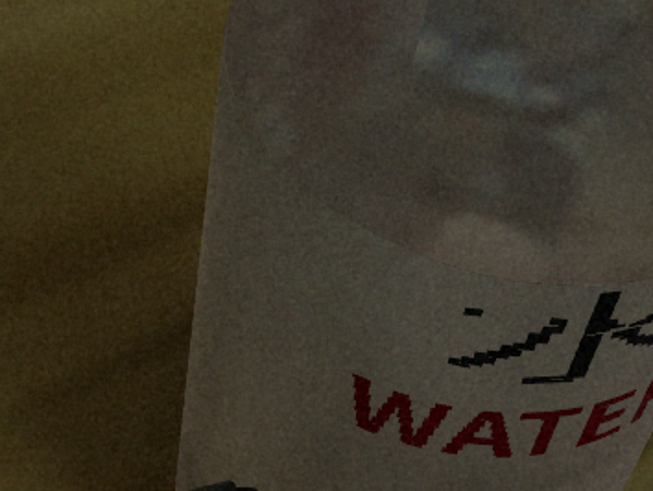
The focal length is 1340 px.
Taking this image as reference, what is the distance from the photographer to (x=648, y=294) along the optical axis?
4.86 inches

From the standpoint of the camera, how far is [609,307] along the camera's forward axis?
12.3 cm

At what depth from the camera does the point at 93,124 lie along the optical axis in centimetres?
25.6

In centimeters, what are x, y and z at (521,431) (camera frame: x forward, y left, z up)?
(13.6, -2.0, -1.9)

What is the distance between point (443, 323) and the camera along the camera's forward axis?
0.409 feet

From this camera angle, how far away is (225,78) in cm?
13.3

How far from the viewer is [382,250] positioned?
0.121 m

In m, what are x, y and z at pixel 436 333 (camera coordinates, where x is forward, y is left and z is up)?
(0.126, -0.010, -0.008)

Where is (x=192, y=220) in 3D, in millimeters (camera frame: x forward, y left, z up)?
(243, 24, 5)

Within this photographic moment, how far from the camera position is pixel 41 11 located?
27.7 cm

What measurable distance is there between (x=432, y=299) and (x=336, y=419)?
0.077 ft

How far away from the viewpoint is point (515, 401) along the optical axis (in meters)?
0.132

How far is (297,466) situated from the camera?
0.150 meters

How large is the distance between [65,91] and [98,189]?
27mm
